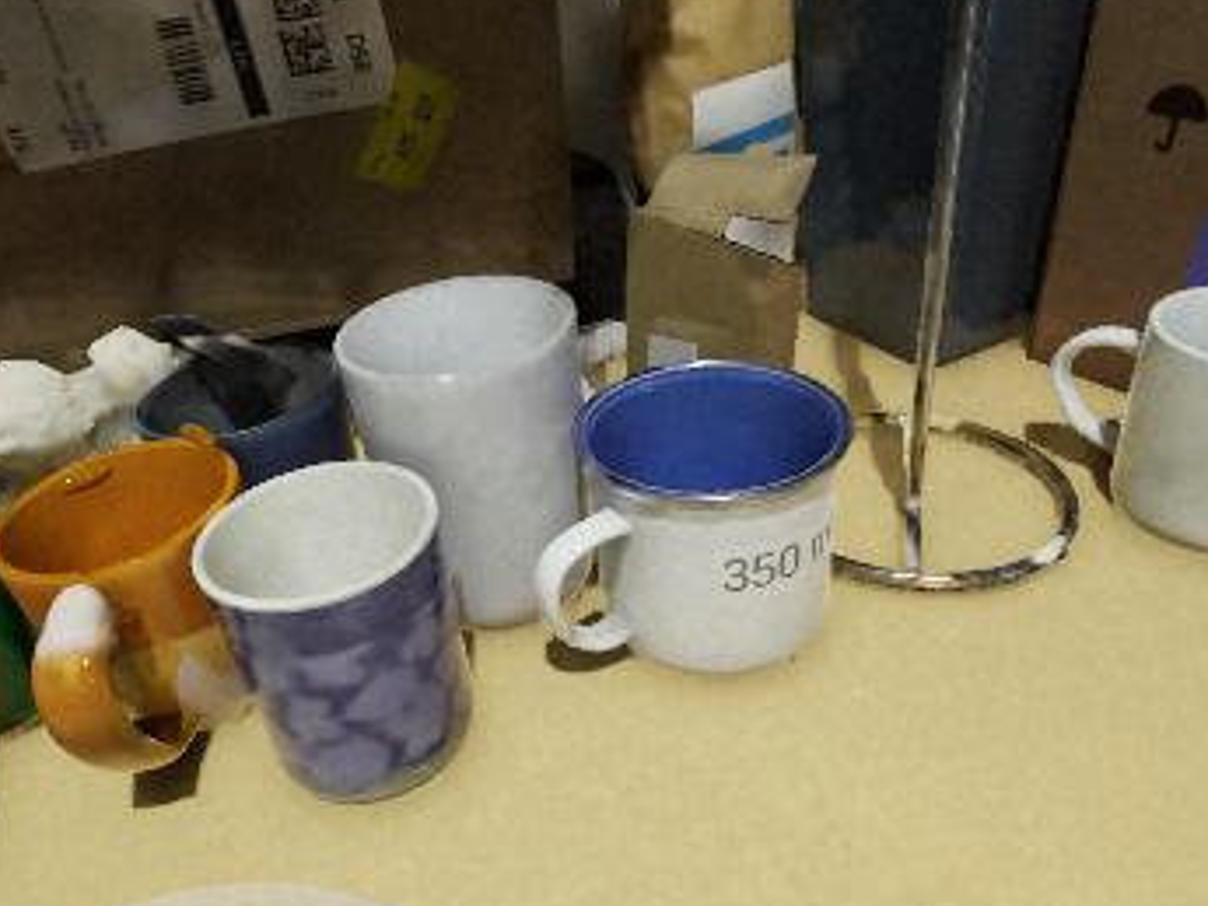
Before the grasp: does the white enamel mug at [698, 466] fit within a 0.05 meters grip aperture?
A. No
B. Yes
A. No
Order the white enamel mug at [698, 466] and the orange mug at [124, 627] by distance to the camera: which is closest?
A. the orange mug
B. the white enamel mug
A. the orange mug
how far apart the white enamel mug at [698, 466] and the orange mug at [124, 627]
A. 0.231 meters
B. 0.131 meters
A. 0.231 meters
